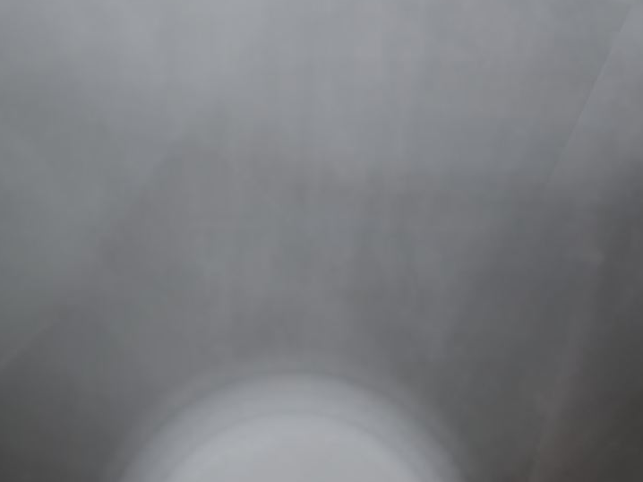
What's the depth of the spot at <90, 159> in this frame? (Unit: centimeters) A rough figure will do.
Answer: About 8 cm.
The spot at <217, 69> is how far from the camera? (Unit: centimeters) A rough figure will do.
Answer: About 8 cm.
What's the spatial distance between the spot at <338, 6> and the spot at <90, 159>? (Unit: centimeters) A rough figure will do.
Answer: About 3 cm.
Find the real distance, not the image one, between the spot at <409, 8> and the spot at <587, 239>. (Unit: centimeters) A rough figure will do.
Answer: About 3 cm.
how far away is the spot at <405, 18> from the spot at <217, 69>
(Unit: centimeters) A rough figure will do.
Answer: About 2 cm.
